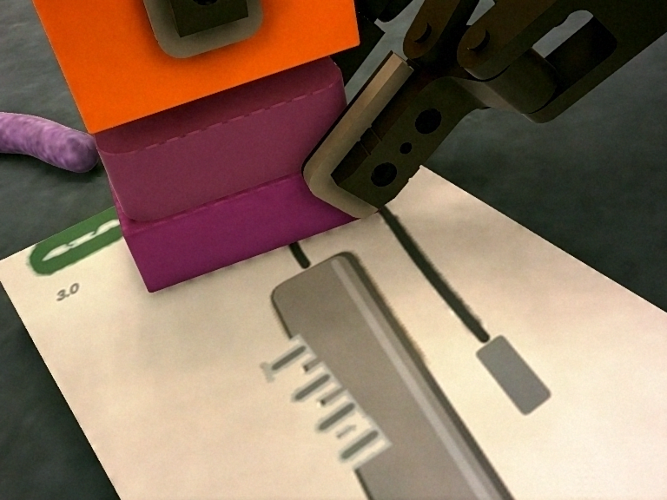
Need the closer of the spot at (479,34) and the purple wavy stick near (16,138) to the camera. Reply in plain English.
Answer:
The spot at (479,34), by the look of it.
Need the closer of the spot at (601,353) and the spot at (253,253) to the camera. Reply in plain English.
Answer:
The spot at (601,353), by the look of it.
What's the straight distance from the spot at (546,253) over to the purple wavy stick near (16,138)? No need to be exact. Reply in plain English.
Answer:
Estimated: 21 centimetres.
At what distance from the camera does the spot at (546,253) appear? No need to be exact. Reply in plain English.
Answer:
The spot at (546,253) sits about 19 centimetres away.
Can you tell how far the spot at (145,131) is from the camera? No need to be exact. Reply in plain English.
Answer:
Approximately 19 centimetres.
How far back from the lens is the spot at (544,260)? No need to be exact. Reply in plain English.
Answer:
Looks like 19 centimetres.
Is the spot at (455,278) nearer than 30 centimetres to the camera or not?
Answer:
Yes
